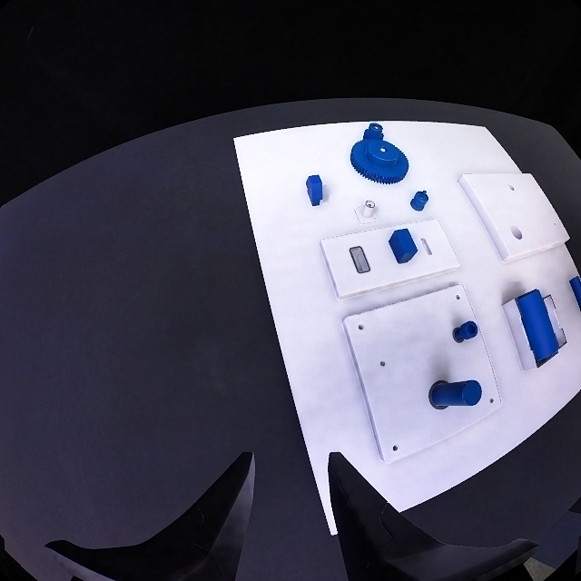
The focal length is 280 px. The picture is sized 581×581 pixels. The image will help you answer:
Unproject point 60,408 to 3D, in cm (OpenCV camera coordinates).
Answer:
(-21.1, 10.8, 17.7)

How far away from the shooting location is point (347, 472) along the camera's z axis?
0.08 metres

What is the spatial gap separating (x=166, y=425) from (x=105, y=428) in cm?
6.0

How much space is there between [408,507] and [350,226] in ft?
0.77

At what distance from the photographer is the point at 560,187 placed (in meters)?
0.28

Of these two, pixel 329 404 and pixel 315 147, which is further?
pixel 315 147

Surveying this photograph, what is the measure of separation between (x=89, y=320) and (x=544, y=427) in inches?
17.61

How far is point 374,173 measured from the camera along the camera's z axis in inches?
9.58

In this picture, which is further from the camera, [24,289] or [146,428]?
[24,289]

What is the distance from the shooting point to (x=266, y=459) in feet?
0.57

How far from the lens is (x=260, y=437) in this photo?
17.9cm

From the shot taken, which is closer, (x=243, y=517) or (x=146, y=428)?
(x=243, y=517)

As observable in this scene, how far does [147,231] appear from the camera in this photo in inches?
9.46

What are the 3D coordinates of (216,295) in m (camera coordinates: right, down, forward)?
(-0.059, 0.004, 0.217)

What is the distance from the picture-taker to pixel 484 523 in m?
0.14

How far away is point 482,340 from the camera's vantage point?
0.19 metres

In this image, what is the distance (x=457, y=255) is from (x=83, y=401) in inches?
14.18
